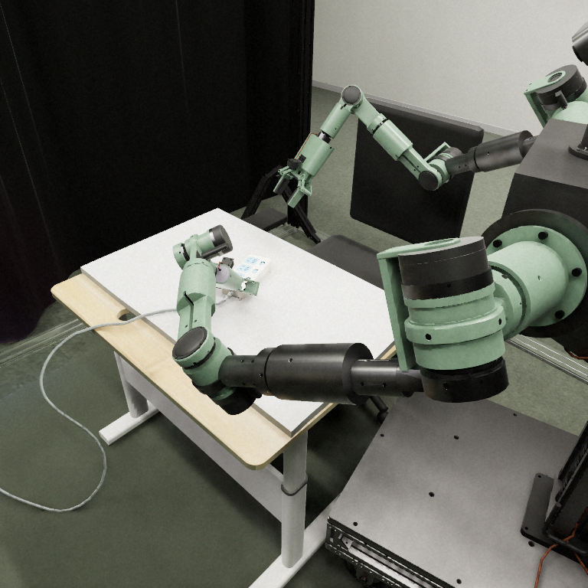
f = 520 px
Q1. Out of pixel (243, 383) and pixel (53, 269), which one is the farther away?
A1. pixel (53, 269)

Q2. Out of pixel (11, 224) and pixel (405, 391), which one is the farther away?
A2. pixel (11, 224)

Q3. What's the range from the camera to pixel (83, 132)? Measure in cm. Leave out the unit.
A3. 222

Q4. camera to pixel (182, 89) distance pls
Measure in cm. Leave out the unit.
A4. 244

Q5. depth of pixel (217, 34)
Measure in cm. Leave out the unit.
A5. 247

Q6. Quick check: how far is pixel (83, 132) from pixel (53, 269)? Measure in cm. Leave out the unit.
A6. 61

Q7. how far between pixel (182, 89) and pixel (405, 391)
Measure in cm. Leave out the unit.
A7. 225

